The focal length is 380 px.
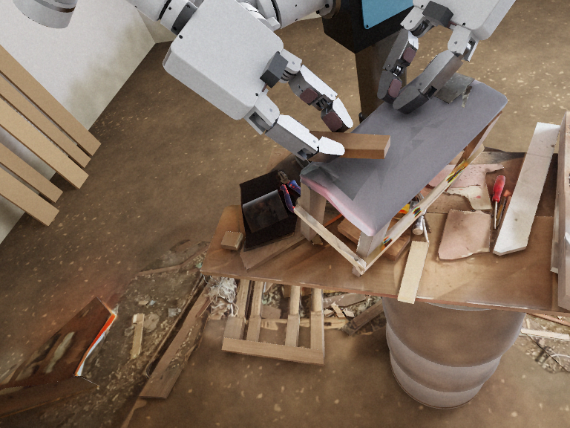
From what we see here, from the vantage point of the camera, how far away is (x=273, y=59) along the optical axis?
21.42 inches

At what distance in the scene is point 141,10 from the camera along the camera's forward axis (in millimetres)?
511

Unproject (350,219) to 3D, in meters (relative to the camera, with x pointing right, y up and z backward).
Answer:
(0.113, -0.010, -0.651)

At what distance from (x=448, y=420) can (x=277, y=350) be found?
73.8 centimetres

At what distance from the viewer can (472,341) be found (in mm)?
925

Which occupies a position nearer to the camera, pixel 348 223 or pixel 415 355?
pixel 348 223

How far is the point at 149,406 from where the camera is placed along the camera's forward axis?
1775 mm

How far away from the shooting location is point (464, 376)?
1.101 m

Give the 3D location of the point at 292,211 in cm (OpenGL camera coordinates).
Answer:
(2.1, 0.7, -98.6)

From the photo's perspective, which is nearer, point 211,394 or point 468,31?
point 468,31

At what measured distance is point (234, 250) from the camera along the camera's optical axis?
1016 mm

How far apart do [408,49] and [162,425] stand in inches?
69.56

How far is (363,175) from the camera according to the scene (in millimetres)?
645

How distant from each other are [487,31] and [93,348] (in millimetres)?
2168

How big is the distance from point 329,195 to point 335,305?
1.229 meters

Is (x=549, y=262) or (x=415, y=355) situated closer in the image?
(x=549, y=262)

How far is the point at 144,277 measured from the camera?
7.302 ft
